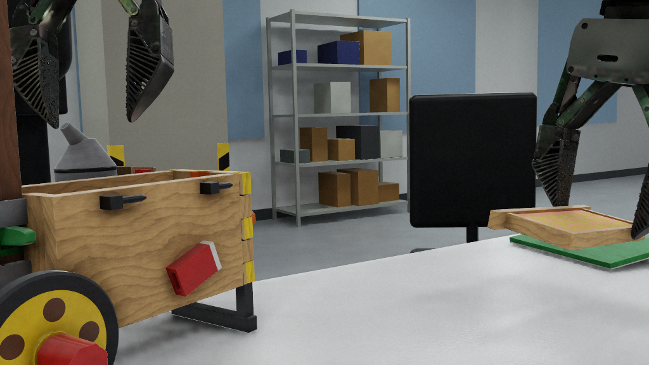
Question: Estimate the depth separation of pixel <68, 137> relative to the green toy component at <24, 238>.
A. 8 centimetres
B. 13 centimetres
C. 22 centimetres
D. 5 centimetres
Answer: B. 13 centimetres

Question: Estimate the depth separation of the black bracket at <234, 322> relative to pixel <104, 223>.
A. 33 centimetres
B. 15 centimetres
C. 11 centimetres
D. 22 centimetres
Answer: C. 11 centimetres

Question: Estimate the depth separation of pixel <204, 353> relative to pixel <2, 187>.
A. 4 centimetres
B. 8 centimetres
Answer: B. 8 centimetres

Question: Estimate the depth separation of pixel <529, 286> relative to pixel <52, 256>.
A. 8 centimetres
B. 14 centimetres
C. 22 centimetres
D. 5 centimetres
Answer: C. 22 centimetres

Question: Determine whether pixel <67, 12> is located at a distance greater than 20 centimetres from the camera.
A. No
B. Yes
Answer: B. Yes

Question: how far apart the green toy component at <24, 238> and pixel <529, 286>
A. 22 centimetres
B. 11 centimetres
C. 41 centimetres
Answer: C. 41 centimetres

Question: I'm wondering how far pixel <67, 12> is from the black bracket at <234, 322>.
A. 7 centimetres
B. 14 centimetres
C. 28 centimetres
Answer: C. 28 centimetres

